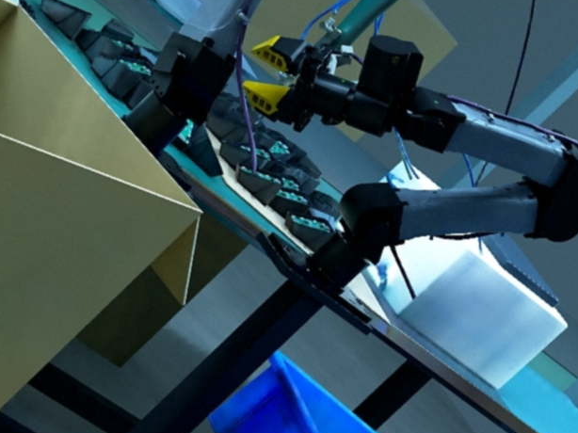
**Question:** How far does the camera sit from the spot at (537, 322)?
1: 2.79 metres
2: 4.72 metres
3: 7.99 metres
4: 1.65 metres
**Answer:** 2

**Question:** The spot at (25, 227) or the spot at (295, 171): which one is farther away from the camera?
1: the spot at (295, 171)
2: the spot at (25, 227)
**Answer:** 1

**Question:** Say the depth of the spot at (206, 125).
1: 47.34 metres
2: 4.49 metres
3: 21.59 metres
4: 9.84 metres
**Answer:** 2

